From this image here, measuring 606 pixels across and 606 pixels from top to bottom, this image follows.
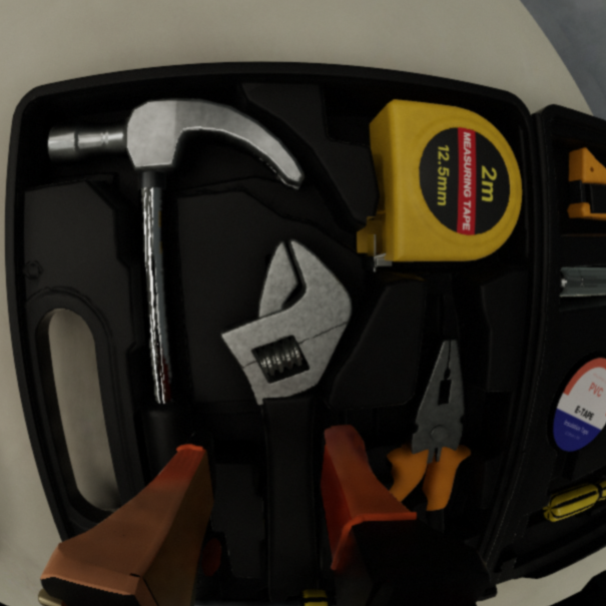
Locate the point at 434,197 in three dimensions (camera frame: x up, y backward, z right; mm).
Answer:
(34, -115, 43)

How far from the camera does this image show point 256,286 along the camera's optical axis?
0.135m

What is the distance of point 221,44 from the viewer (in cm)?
13.1

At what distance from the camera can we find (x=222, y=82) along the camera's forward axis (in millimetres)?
110

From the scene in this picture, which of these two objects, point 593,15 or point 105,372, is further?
point 593,15

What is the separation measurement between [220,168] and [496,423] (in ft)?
0.519

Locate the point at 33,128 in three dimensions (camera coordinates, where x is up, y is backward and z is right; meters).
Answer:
(0.065, -0.106, -0.102)

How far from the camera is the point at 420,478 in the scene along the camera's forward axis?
147mm

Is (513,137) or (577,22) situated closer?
(513,137)

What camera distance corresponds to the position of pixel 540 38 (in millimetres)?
144

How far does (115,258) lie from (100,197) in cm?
2.2

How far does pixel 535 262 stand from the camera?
5.02 inches

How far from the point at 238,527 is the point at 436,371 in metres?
0.104

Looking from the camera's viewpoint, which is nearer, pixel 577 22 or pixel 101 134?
pixel 101 134

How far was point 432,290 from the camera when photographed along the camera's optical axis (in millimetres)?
148

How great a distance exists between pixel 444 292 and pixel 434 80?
0.275 feet

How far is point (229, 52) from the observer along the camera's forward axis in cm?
13.2
